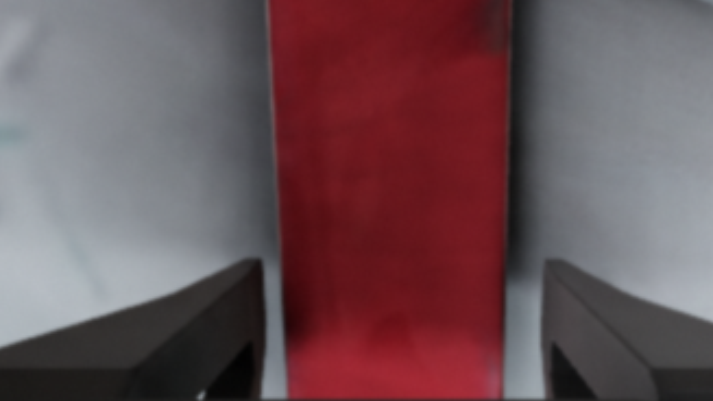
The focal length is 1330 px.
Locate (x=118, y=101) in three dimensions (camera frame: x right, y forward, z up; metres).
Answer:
(-0.036, 0.204, 0.015)

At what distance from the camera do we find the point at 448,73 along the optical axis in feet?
0.59

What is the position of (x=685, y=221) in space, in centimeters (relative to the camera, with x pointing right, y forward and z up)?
(5.1, 20.3, -0.3)

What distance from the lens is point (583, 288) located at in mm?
170

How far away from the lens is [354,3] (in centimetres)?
17.8

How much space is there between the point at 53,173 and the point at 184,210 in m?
0.02

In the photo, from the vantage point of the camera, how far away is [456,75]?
7.10 inches

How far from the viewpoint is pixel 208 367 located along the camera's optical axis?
0.522 ft

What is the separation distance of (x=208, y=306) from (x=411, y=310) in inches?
1.80

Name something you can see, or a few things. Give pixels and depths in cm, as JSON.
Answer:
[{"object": "red strip", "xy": [389, 216], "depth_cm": 19.1}]

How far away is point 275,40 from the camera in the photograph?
0.18 meters

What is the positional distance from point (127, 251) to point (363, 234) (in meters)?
0.04

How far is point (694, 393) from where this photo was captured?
12.1cm

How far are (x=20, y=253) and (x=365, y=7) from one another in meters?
0.08

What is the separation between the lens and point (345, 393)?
0.20 metres
